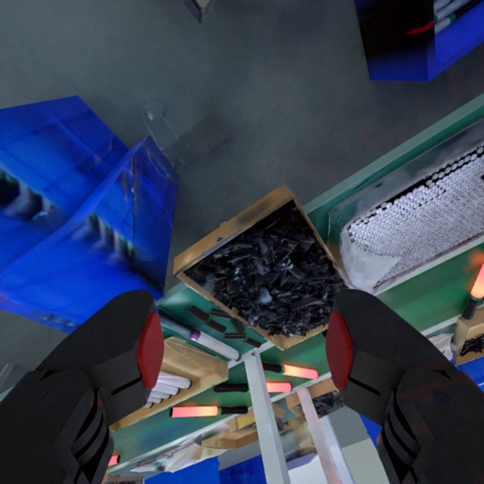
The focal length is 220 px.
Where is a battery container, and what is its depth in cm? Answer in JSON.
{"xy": [367, 266], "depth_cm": 46.7}
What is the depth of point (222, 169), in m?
1.11
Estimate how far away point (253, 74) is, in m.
0.91
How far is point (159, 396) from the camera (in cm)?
70.0
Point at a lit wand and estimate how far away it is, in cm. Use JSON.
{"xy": [227, 411], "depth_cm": 91.5}
